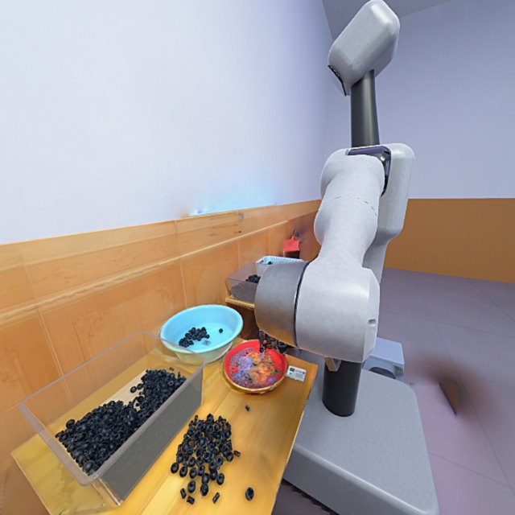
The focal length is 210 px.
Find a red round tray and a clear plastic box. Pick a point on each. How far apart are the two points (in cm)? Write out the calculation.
Red round tray: pixel (269, 379), depth ≈ 67.9 cm
Clear plastic box: pixel (112, 368), depth ≈ 63.2 cm
Offset across the image ≈ 48.4 cm
Depth offset = 67.9 − 63.2 = 4.7 cm
Straight-line distance = √(offset across the image² + depth offset²) = √(48.4² + 4.7²) = 48.6 cm
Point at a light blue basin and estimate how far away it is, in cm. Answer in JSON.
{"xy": [181, 325], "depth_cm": 89.1}
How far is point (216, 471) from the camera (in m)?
0.446
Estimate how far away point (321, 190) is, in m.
0.415
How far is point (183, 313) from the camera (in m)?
0.912
